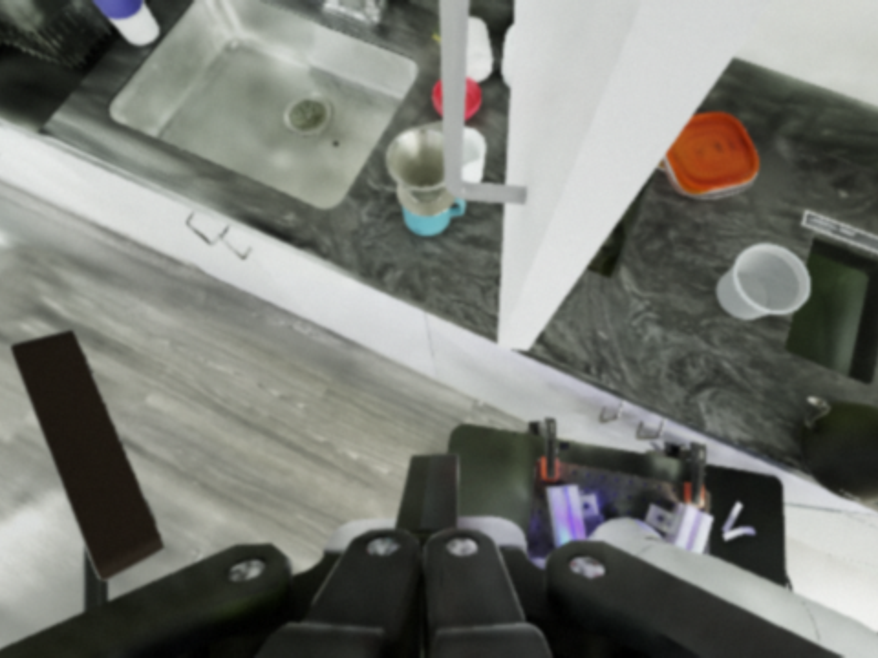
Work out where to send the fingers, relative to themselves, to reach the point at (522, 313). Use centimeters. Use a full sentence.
The hand-frame displacement from the fingertips to the point at (522, 313) is 3.7 centimeters to the right, 4.0 centimeters up and 10.0 centimeters forward.
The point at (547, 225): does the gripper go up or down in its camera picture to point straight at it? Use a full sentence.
Seen from the hand camera, aiming at the point at (547, 225) calls for a shift up.
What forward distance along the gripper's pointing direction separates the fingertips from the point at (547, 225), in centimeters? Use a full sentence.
In the pointing direction, the distance still to close between the jaws and the point at (547, 225) is 2.5 centimeters.
